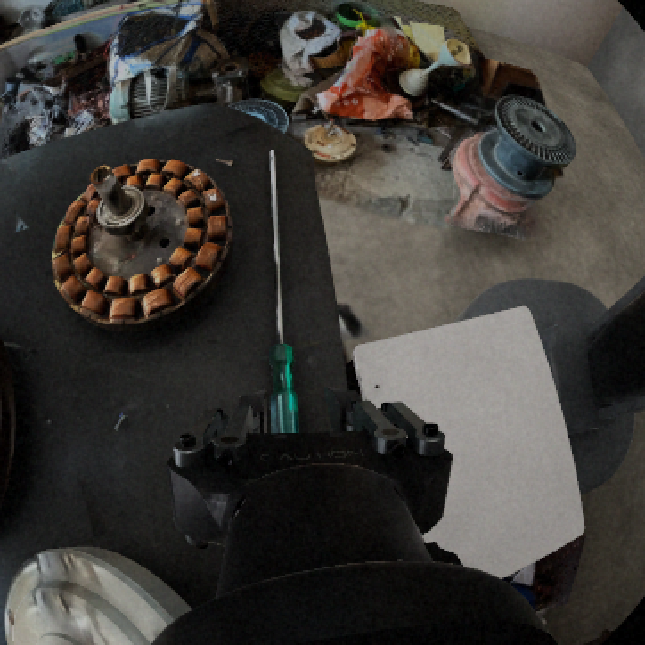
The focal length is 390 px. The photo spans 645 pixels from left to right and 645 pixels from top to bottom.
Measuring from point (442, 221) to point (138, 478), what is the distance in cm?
120.9

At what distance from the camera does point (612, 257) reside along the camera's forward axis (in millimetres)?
1305

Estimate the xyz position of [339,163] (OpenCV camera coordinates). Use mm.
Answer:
(66, -543, 1275)

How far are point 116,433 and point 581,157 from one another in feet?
6.722

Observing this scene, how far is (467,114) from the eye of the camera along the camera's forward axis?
1.265 metres

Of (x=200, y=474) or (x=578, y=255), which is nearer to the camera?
(x=200, y=474)

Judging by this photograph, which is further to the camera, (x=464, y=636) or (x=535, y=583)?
(x=535, y=583)

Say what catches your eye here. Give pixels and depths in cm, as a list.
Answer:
- large copper stator (175, 244): 26.3 cm
- orange plastic bag (371, 98): 122.3 cm
- long green screwdriver (282, 355): 26.9 cm

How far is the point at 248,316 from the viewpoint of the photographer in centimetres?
29.6

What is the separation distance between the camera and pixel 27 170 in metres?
0.325

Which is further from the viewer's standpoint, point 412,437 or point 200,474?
point 412,437

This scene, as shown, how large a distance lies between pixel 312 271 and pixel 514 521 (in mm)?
432

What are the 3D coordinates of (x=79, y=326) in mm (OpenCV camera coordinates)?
(-196, 3, 277)

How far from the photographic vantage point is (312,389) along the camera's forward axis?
28.3 centimetres

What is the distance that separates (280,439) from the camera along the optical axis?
135mm

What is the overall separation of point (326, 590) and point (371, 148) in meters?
1.444

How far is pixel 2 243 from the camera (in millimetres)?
294

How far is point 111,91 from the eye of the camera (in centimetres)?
106.1
